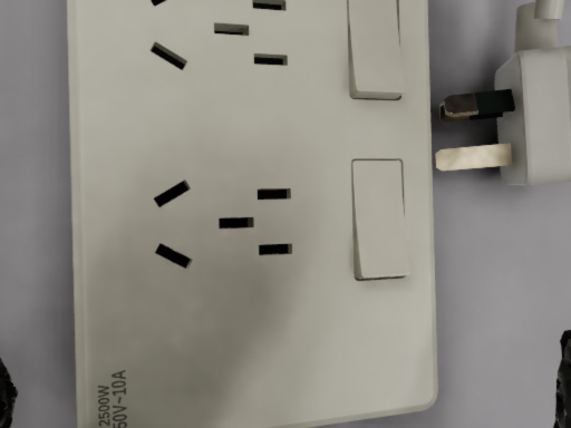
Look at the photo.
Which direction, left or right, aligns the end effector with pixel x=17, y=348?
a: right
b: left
b
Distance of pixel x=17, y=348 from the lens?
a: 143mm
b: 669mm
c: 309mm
a
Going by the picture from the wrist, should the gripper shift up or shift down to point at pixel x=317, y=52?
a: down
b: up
b
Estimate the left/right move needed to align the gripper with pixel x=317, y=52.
9mm right
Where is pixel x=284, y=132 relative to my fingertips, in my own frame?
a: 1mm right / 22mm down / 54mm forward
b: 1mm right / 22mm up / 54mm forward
b
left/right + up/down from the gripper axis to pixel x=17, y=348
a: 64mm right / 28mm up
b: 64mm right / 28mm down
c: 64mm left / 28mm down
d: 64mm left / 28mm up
c
